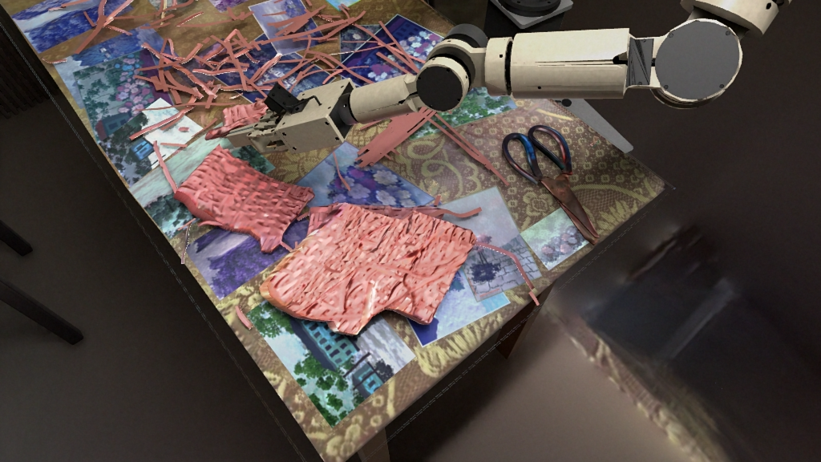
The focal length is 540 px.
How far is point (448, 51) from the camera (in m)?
0.592
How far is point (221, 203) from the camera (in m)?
0.765
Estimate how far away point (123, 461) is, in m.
1.314
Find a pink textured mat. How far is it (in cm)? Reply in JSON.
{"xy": [232, 195], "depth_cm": 77.5}
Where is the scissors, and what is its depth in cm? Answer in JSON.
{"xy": [572, 201], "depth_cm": 78.9}
